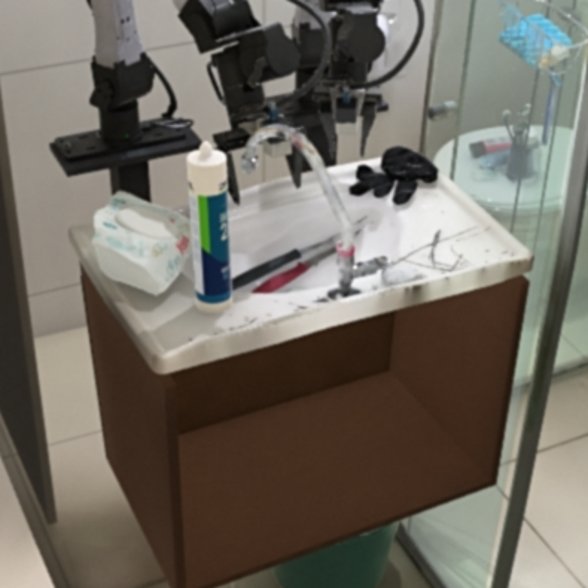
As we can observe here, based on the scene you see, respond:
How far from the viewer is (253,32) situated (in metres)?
1.641

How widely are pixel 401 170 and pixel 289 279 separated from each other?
25.5 cm

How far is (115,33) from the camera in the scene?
183.7 cm

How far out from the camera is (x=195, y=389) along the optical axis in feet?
6.606

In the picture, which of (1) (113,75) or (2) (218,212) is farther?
(1) (113,75)

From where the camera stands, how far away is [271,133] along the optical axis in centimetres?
156.2

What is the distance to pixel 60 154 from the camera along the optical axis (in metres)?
1.949

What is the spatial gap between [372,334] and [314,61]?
47.7 cm

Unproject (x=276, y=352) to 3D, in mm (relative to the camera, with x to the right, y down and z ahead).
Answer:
(-29, 97, 2047)

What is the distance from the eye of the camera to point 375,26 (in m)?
1.702

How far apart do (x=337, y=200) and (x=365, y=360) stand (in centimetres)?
63.6

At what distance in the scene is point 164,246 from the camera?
1.653 metres

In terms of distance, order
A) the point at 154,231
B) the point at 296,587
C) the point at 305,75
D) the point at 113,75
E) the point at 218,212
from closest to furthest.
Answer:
the point at 218,212
the point at 154,231
the point at 113,75
the point at 305,75
the point at 296,587

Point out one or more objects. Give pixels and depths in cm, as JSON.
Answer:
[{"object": "chrome tap spout", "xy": [347, 237], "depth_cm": 158.7}, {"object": "black glove", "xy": [416, 164], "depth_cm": 191.0}]

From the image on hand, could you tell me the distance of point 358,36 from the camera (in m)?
1.702

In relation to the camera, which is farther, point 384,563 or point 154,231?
point 384,563

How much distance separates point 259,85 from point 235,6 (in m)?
0.111

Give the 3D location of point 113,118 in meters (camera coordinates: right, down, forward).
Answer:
(-0.278, -0.273, 1.929)
